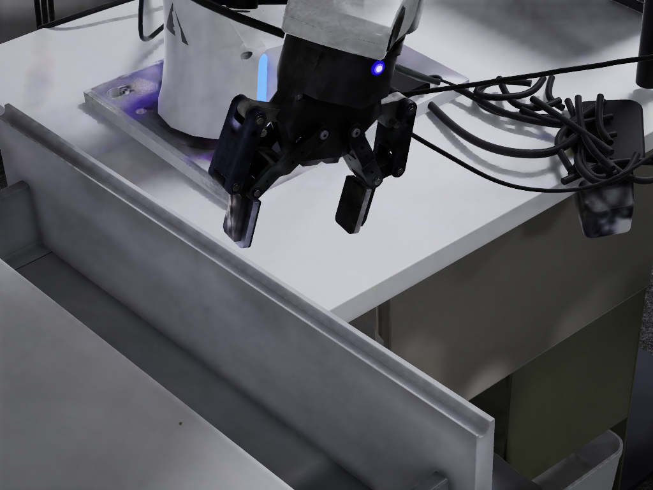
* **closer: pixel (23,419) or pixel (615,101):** pixel (23,419)
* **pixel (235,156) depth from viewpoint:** 0.9 metres
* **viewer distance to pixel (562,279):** 1.5 metres
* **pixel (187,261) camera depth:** 1.1 metres
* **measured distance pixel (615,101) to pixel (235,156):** 0.6 metres
